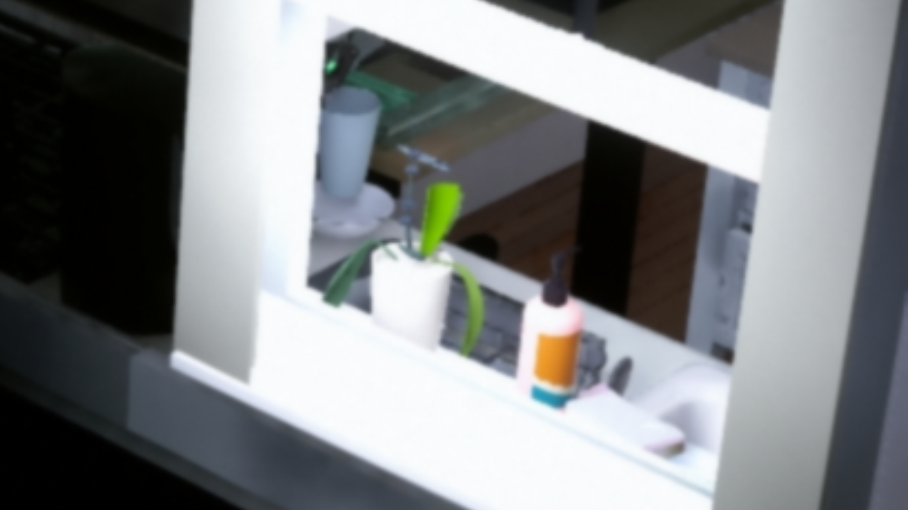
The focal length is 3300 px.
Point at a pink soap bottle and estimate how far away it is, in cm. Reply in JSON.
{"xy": [553, 386], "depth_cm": 340.0}
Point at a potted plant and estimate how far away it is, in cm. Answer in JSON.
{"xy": [421, 301], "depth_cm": 347.0}
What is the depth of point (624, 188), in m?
5.720
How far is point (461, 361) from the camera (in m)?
3.527
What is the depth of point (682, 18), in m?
5.225
